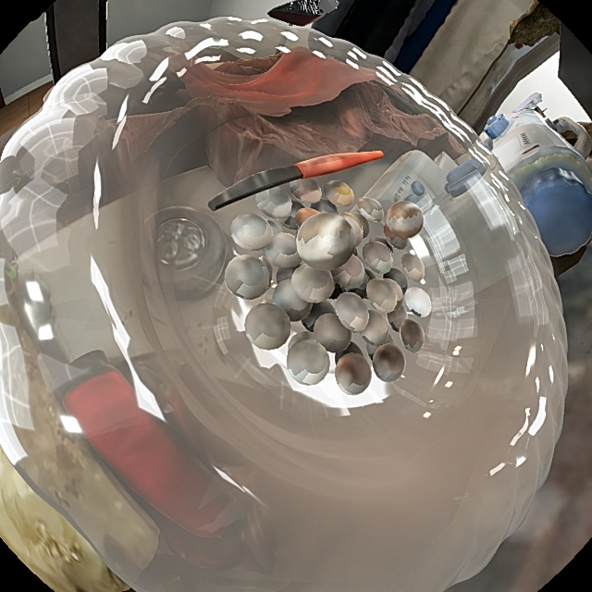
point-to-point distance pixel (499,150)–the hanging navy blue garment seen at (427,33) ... 499mm
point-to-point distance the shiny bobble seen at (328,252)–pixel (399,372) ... 62mm
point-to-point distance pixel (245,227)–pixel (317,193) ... 43mm
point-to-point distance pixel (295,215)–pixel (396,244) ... 56mm
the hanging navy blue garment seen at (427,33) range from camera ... 313mm
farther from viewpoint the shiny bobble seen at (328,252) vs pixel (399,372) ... Pixel (399,372)
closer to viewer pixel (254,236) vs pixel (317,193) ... Pixel (254,236)
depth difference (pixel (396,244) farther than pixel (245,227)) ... 34mm
